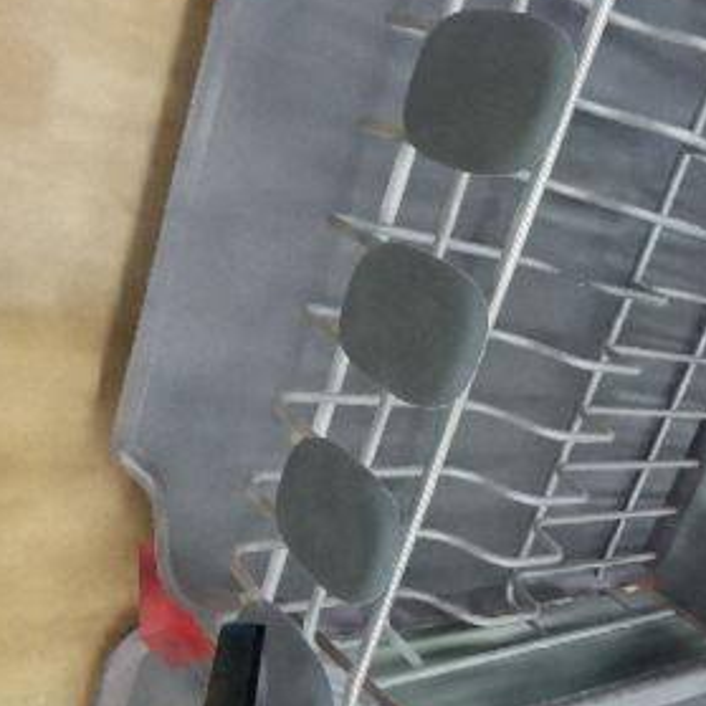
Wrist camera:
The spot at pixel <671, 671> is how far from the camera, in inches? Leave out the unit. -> 18.3
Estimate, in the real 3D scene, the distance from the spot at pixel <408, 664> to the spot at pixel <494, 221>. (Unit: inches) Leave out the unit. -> 7.4
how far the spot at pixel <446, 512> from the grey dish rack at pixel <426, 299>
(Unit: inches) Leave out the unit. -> 8.7
